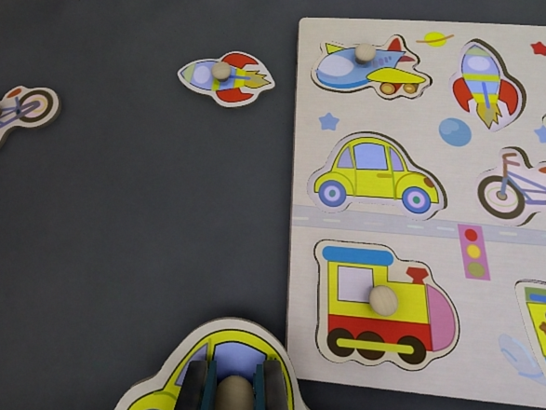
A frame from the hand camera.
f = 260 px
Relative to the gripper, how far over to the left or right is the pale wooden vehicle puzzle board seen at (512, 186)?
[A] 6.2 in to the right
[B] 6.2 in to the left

[A] 6.2 in to the right

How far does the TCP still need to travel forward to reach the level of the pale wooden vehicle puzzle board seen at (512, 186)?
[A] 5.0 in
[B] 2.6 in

[B] 2.6 in

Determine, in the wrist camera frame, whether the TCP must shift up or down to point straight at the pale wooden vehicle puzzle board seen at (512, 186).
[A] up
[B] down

[A] up

